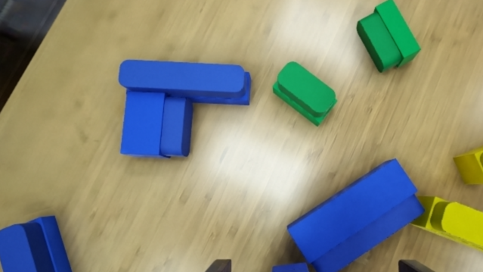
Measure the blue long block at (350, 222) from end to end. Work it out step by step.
Actual span: about 12.6 cm
Edge pixels: (303, 254), (411, 182)
Apparent span = sqrt((411 - 303)^2 + (254 - 182)^2) = 130 px
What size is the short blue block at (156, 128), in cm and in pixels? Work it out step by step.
Actual span: about 6.5 cm
Edge pixels: (154, 157), (159, 92)
Apparent span = sqrt((159 - 154)^2 + (157 - 92)^2) = 65 px
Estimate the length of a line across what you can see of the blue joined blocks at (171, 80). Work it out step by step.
Actual span: about 12.9 cm
Edge pixels: (118, 78), (250, 85)
Apparent span = sqrt((250 - 118)^2 + (85 - 78)^2) = 132 px
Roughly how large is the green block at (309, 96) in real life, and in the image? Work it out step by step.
Actual span: about 6.5 cm
Edge pixels: (279, 72), (329, 111)
Apparent span = sqrt((329 - 279)^2 + (111 - 72)^2) = 63 px
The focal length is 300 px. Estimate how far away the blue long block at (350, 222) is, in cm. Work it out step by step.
Distance = focal length * actual span / apparent span = 300 * 12.6 / 130 = 29.1 cm
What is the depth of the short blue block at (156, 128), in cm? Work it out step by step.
Distance = focal length * actual span / apparent span = 300 * 6.5 / 65 = 30.0 cm
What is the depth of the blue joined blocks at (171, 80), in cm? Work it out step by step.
Distance = focal length * actual span / apparent span = 300 * 12.9 / 132 = 29.3 cm
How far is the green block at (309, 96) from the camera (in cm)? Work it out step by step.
Distance = focal length * actual span / apparent span = 300 * 6.5 / 63 = 31.0 cm
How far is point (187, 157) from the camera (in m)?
0.327
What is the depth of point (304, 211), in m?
0.321
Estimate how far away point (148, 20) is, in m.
0.346
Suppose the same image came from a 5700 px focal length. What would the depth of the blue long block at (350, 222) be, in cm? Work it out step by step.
Distance = focal length * actual span / apparent span = 5700 * 12.6 / 130 = 552.5 cm
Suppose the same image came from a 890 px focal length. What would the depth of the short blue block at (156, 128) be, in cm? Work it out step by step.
Distance = focal length * actual span / apparent span = 890 * 6.5 / 65 = 89.0 cm
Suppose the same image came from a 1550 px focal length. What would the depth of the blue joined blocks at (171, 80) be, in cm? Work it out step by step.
Distance = focal length * actual span / apparent span = 1550 * 12.9 / 132 = 151.5 cm
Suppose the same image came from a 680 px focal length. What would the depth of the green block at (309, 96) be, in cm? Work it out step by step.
Distance = focal length * actual span / apparent span = 680 * 6.5 / 63 = 70.2 cm
